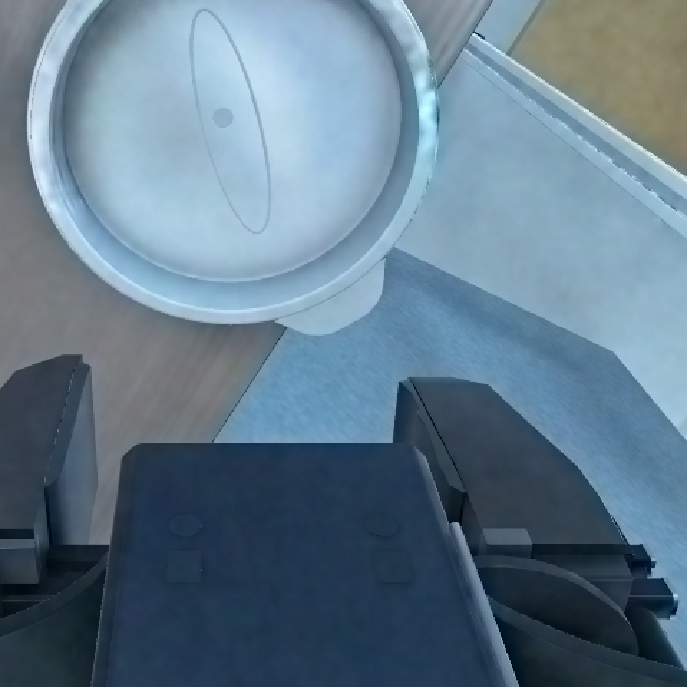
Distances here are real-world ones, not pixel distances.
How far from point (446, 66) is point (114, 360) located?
10.4cm

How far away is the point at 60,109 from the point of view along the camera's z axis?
0.160m

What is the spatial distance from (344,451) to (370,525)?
0.011m

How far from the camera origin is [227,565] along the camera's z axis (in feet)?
0.247

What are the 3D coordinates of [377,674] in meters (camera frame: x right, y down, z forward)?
(0.002, 0.022, 0.067)

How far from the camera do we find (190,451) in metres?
0.088

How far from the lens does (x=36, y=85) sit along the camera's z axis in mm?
149

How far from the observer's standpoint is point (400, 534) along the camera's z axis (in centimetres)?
8.1

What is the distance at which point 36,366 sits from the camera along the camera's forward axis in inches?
5.79

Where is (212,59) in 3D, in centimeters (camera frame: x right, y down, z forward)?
(-2.2, -4.8, 16.2)

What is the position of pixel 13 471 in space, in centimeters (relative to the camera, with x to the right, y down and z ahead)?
(-4.2, 1.6, 12.0)

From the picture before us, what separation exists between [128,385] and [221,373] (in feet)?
0.077

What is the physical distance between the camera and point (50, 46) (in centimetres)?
14.7

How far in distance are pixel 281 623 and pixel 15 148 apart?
0.167 m

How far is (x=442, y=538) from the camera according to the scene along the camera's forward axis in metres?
0.081

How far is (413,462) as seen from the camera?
0.294 feet
